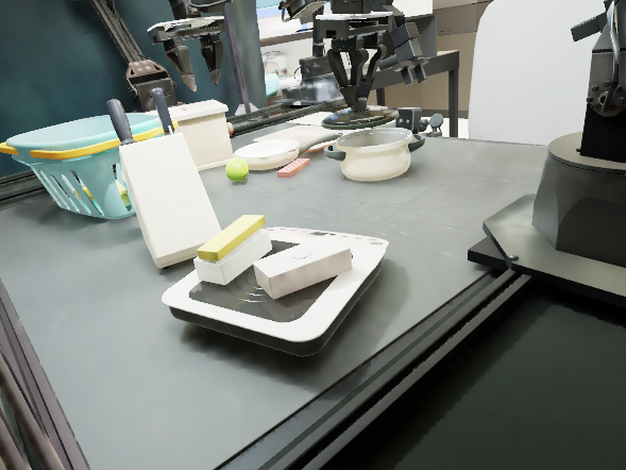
Q: distance between the knife block near (166,227) and the toy pot near (384,156)? No need to be exact.
=> 33 cm
Q: distance between the surface at (256,315) and the surface at (136,460)? No need to be exact.
=> 12 cm
Q: distance between the red flat block near (300,162) and the teal bin near (54,146)? No need to be exact.
=> 38 cm
